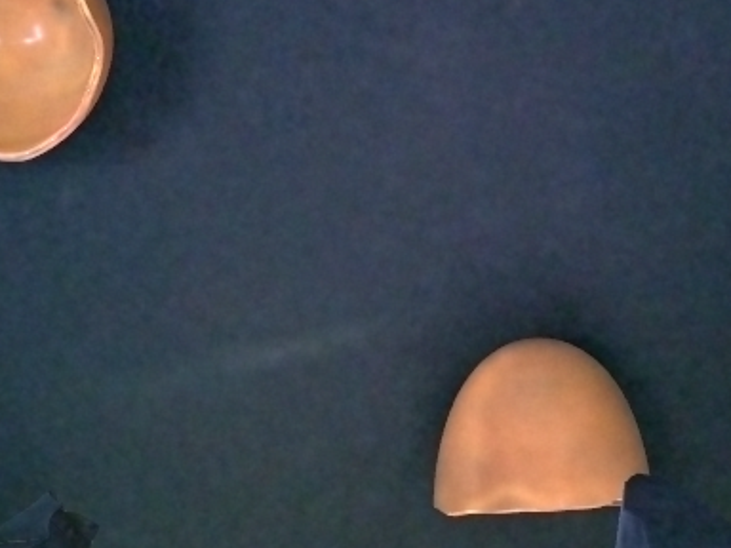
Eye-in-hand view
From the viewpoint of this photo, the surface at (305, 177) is twenty-seven centimetres away.
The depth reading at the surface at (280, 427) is twenty-nine centimetres.
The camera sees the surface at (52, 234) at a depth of twenty-eight centimetres.
